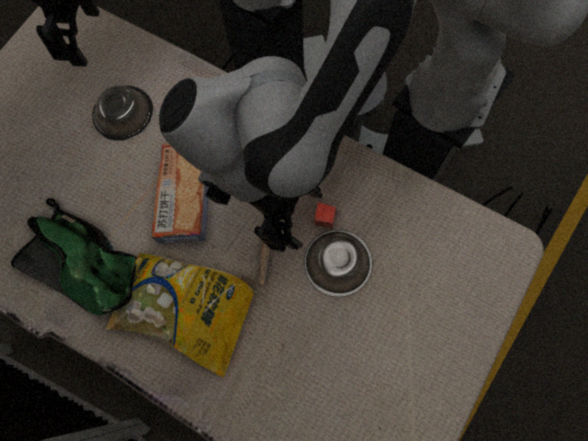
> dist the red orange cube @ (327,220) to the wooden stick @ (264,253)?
13.7 cm.
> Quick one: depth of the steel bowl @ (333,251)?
94.5 cm.
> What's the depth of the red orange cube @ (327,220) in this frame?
97.3 cm.
